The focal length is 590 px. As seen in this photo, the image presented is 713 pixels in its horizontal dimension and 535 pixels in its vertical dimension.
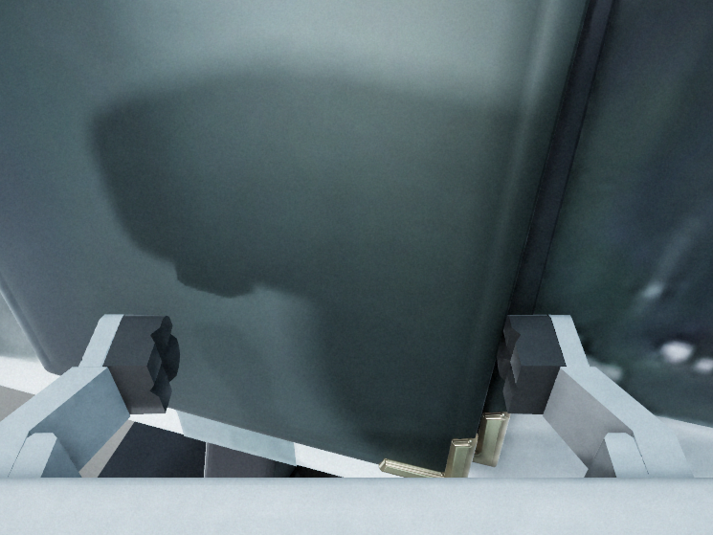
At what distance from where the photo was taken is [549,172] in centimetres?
11.5

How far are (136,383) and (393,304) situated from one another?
0.06 m

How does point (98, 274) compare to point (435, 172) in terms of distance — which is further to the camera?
point (98, 274)

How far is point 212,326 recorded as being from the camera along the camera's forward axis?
0.17 m

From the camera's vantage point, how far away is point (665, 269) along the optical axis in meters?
0.12

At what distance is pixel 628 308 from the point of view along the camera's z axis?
135 mm

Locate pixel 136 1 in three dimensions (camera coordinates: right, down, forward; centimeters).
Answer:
(-4.0, -4.8, 10.9)

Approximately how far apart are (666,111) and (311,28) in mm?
64

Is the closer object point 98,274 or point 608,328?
point 608,328

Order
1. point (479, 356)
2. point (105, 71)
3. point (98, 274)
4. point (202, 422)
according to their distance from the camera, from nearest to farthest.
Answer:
point (105, 71), point (479, 356), point (98, 274), point (202, 422)

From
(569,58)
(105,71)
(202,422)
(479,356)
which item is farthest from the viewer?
(202,422)

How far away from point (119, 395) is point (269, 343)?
45mm

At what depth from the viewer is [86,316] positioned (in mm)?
184

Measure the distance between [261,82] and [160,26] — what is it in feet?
0.07

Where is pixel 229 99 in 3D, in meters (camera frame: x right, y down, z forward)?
(-0.025, -0.033, 0.117)

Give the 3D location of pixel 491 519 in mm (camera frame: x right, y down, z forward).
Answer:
(21, 39, 90)

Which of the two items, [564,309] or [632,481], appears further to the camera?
[564,309]

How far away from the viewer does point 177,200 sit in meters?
0.14

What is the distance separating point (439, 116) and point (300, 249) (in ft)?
0.16

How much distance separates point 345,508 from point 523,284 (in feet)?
0.22

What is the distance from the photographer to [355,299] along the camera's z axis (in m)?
0.14

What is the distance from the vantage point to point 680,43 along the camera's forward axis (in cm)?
9.7

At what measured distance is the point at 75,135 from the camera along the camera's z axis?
5.34 inches
